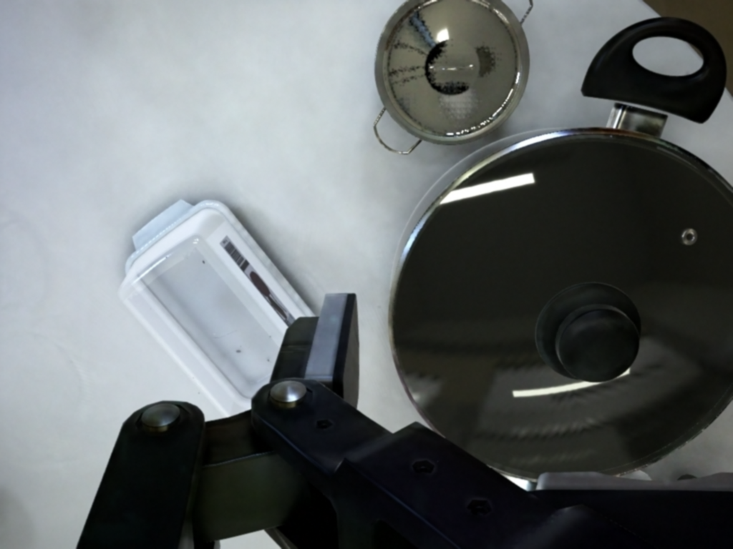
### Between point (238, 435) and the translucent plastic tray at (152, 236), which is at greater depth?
the translucent plastic tray at (152, 236)

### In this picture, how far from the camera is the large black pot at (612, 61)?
423 millimeters

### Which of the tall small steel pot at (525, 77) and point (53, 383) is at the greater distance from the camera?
point (53, 383)

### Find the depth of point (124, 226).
567 millimeters

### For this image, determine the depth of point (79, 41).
526 millimeters

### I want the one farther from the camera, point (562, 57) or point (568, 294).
point (562, 57)

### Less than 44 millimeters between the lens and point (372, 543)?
no

